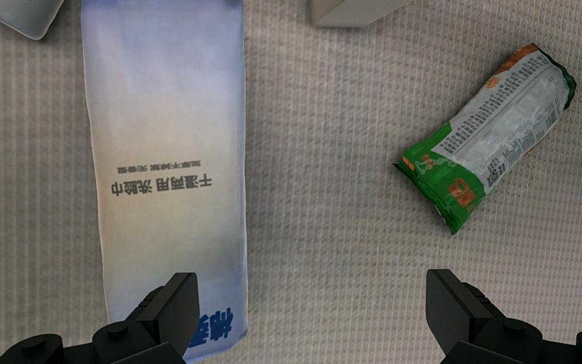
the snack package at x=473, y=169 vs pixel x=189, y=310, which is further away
snack package at x=473, y=169
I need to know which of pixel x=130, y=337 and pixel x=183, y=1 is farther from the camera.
pixel x=183, y=1
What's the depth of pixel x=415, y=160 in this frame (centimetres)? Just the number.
34.8
